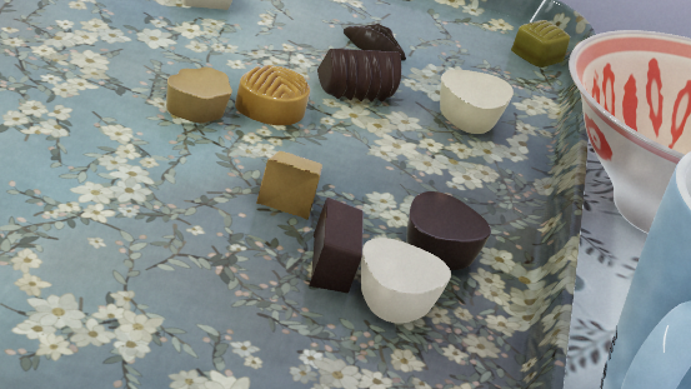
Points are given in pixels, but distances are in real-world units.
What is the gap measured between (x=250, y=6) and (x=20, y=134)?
18.2 centimetres

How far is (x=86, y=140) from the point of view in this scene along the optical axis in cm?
59.7

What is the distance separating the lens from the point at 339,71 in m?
0.67

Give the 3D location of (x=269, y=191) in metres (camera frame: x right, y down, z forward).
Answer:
(-0.030, -0.001, 0.584)

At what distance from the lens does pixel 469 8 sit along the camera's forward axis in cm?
80.2

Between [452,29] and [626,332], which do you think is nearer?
[626,332]

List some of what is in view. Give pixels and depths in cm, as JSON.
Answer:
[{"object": "light brown square chocolate", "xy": [280, 180], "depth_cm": 58.2}, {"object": "dark chocolate block", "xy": [343, 232], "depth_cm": 55.0}, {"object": "dark ridged chocolate", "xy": [382, 70], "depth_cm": 67.6}, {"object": "dark rounded triangular chocolate", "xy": [452, 243], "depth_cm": 56.8}]

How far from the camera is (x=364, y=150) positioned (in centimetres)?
64.1

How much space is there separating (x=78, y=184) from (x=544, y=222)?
0.643ft

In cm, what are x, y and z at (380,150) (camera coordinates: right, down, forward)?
(1.5, -1.9, 64.5)

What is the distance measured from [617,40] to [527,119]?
59 millimetres

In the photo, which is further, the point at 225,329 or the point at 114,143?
the point at 114,143

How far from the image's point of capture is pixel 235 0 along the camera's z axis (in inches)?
29.13

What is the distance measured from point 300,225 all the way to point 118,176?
0.07 meters

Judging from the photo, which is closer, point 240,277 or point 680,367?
point 680,367

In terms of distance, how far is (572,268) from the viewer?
1.891 feet

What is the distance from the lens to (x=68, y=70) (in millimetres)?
641

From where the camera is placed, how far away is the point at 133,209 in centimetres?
56.3
